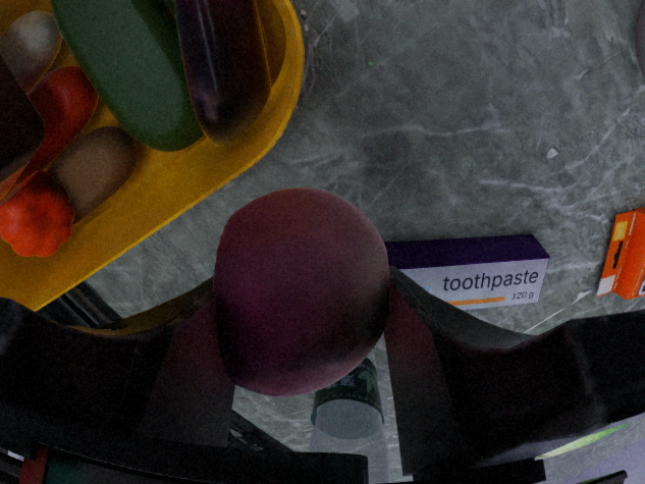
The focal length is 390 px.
Question: Is the gripper going to be short of the dark eggplant even after moving 0.06m in the direction it points?
Answer: Yes

Question: How far would the fingers have to move in a straight line to touch the potato?
Answer: Roughly 0.202m

Question: What's the sideways correction so the jaws line up with the dark eggplant?
Answer: Left: 0.043m

